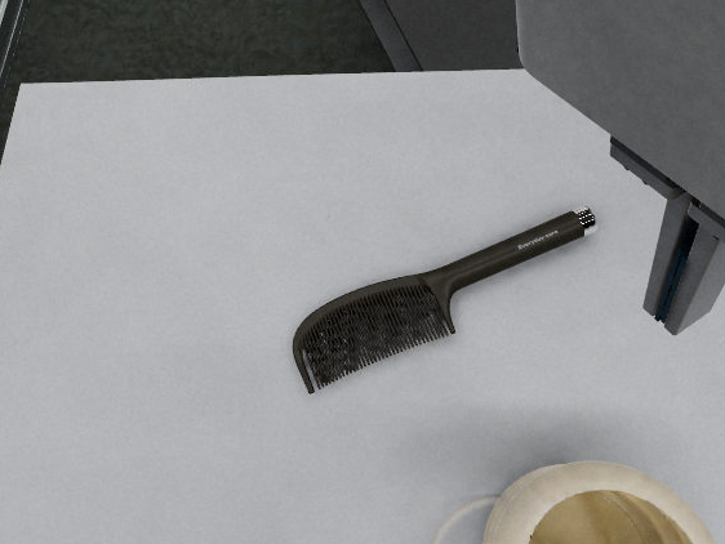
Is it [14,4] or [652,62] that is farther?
[14,4]

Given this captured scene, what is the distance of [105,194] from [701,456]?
44.4 cm

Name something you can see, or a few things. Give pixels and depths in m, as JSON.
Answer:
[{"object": "dark brown comb", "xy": [523, 249], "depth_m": 0.441}]

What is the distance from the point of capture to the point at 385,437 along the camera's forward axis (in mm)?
435

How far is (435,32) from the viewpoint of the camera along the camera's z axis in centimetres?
92.2

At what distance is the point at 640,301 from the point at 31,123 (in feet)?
1.57

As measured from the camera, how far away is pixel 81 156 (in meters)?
0.52

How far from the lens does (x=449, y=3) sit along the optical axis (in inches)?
36.76

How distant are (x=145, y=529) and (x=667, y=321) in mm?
339

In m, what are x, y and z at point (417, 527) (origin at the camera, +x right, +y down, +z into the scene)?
(0.033, 0.157, 0.417)

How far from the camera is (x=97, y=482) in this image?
0.44 m

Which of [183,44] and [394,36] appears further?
[183,44]

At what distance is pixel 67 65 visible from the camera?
133.2 centimetres

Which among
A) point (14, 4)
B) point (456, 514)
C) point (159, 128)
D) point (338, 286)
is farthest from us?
point (14, 4)

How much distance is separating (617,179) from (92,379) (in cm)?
39.0

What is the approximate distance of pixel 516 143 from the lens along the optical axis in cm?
48.5

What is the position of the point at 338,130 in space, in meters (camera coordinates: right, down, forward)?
(-0.018, -0.106, 0.503)

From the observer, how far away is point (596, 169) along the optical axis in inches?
18.65
